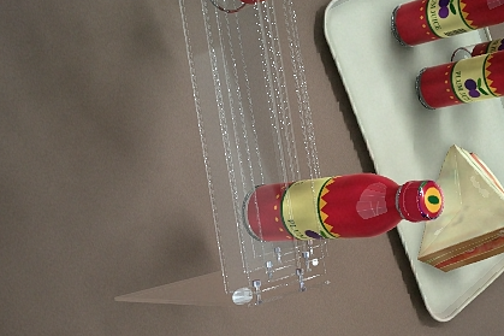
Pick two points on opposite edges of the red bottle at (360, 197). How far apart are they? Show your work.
Real size ≈ 4.7 cm
Opposite edges: (357, 173), (365, 237)
Size in the image = √((365 - 357)² + (237 - 173)²) = 64 px
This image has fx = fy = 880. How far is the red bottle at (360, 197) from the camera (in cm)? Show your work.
Depth = focal length · real size / size in the image = 880 · 4.7 / 64 = 64.6 cm
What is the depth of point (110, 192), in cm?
74.3
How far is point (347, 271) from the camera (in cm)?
91.6
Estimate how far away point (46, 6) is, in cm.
71.6
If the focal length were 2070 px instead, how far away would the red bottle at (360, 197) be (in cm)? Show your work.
Depth = focal length · real size / size in the image = 2070 · 4.7 / 64 = 152.0 cm
